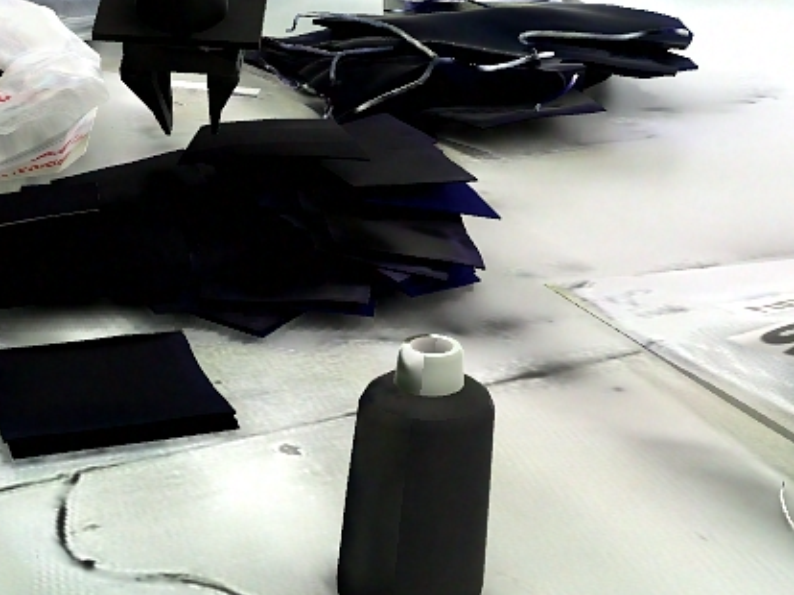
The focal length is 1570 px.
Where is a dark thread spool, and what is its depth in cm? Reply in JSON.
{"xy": [419, 507], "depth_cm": 62.0}
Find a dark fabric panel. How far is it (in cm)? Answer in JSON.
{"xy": [551, 25], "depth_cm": 146.6}
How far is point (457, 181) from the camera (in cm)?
101.8
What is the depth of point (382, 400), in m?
0.62
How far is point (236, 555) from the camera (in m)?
0.68
